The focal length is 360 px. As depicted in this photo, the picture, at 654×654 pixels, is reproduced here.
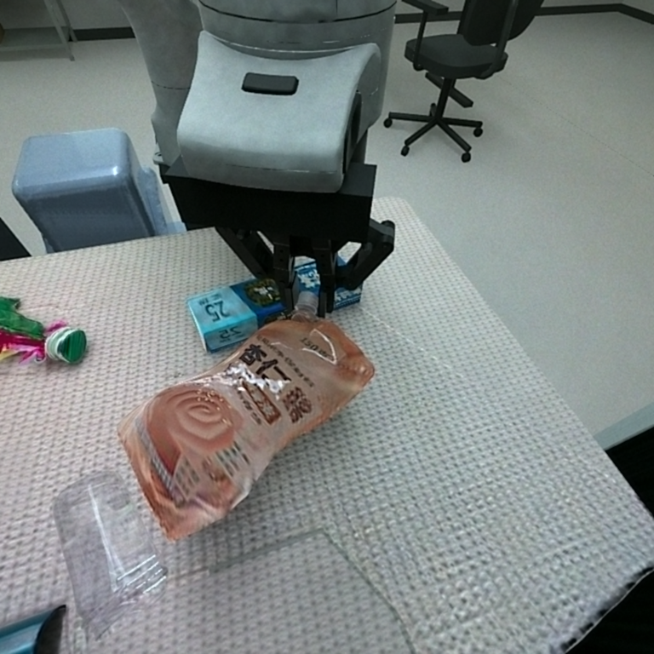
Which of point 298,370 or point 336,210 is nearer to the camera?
point 336,210

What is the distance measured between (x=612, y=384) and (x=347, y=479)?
4.459ft

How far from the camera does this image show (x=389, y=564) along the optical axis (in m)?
0.333

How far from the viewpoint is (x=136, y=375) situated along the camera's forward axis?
1.437ft

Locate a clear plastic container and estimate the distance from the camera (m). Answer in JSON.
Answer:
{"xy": [124, 553], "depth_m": 0.286}

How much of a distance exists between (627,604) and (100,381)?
76.7 cm

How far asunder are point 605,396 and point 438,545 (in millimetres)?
1266

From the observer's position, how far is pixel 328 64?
14.2cm

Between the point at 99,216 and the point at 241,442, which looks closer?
the point at 241,442

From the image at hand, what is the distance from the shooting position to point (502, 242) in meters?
1.743

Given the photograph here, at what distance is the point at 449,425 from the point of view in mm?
416

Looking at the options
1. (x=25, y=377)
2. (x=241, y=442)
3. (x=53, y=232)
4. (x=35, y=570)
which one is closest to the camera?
(x=241, y=442)

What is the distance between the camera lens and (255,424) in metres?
0.263

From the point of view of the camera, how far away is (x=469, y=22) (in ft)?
5.295

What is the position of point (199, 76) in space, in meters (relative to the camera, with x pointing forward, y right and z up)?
(0.143, -0.050, 0.099)

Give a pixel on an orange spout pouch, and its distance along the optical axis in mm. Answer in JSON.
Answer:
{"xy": [290, 365], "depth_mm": 284}

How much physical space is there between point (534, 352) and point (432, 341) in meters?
1.087

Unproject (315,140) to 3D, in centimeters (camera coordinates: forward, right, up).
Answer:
(13.0, -0.4, 6.7)

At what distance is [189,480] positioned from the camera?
0.235 meters
